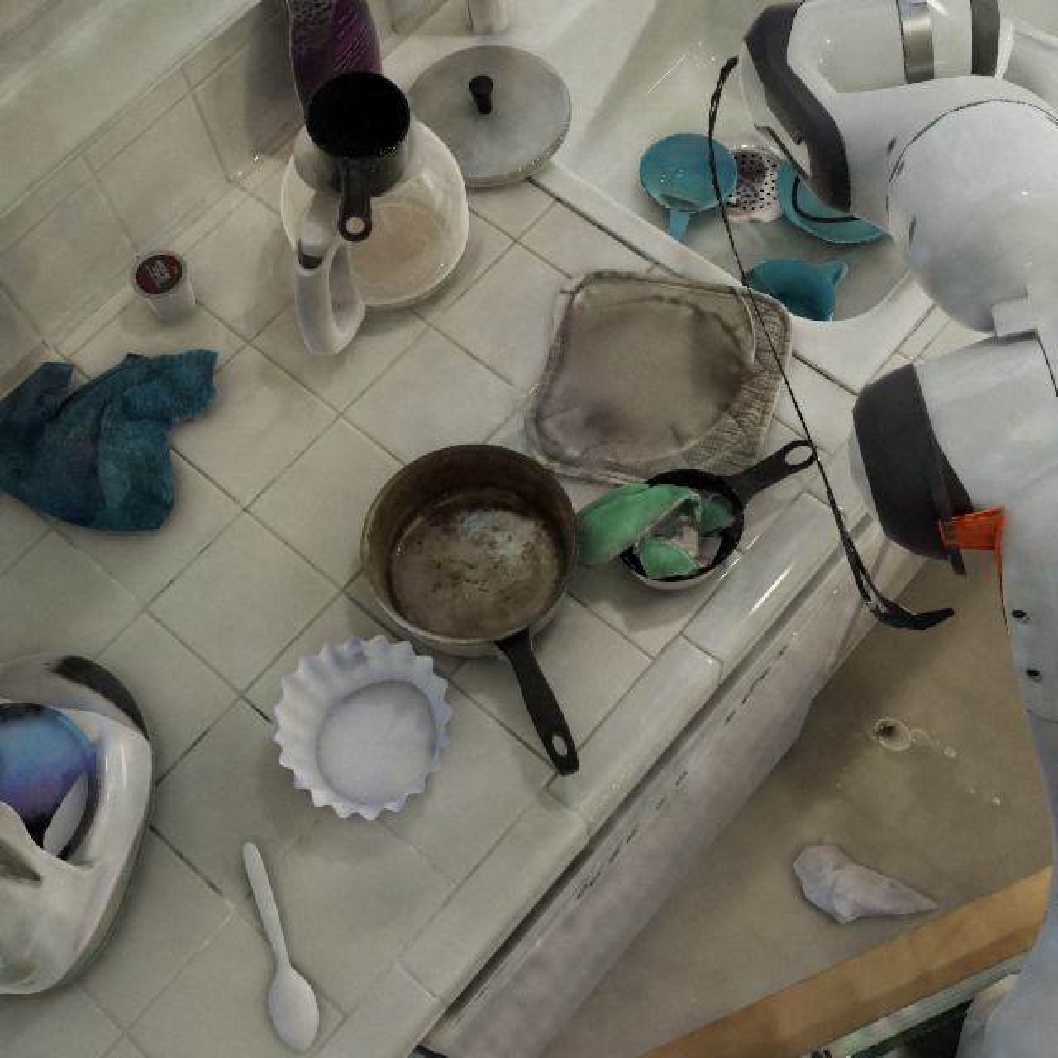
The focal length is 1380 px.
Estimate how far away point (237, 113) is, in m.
1.210
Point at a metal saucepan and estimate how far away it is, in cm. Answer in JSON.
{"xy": [491, 531], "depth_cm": 109.2}
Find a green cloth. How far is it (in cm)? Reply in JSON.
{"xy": [635, 516], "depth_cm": 102.4}
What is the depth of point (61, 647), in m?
1.079
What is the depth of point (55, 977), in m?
0.942
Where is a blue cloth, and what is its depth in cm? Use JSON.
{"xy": [42, 435], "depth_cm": 112.8}
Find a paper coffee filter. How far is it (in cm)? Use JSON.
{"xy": [324, 733], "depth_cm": 103.3}
